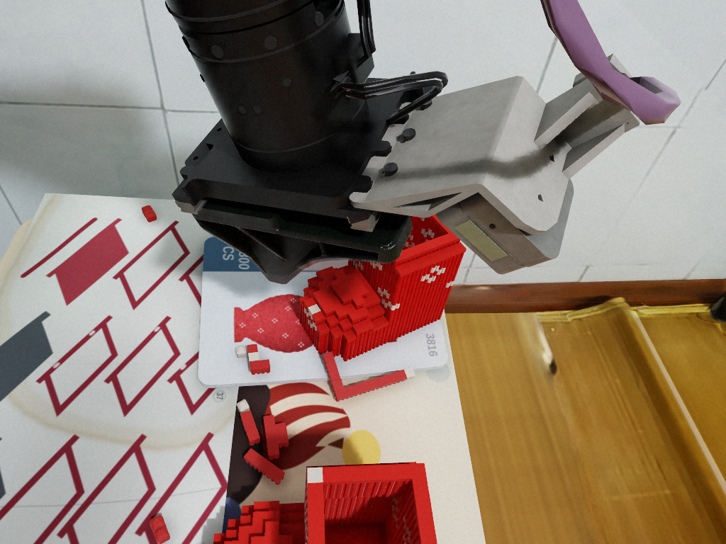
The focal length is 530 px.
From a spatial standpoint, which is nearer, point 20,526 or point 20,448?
point 20,526

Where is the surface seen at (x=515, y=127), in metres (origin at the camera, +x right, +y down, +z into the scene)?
(0.051, -0.048, 0.177)

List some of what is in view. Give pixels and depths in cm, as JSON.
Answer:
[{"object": "short red bar", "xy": [249, 420], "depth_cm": 35.1}]

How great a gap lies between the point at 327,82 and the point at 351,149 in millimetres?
30

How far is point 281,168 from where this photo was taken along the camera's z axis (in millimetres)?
201

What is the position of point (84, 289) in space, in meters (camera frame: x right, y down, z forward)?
(-0.218, 0.014, 0.413)

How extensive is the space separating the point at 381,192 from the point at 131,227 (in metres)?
0.35

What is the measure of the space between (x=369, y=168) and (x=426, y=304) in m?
0.21

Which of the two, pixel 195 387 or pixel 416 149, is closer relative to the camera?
pixel 416 149

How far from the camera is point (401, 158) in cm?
19.4

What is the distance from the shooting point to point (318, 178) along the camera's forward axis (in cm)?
19.7

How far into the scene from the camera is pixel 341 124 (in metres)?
0.20

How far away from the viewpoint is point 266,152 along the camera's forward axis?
19.6 cm

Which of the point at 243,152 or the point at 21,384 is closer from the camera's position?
the point at 243,152

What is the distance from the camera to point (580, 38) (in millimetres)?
101

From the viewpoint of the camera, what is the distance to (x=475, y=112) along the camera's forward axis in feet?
0.62

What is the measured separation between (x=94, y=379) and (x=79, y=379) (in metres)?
0.01

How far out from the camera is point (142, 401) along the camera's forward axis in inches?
14.06
